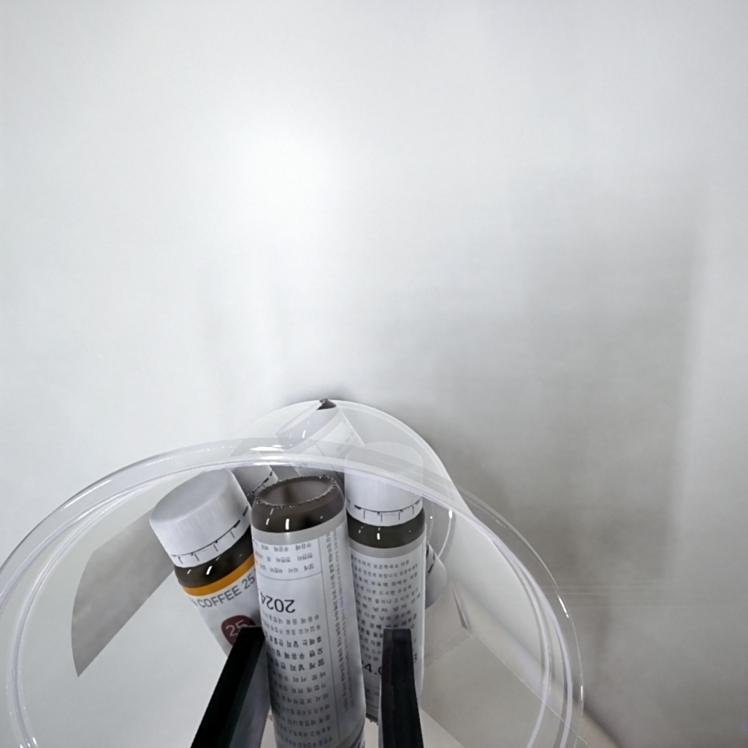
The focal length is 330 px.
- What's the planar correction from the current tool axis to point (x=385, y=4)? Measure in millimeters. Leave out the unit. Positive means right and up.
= [15, 179]
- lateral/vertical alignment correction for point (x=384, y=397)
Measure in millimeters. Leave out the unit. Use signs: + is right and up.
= [16, 53]
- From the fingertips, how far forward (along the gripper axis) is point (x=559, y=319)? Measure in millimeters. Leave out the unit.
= 54
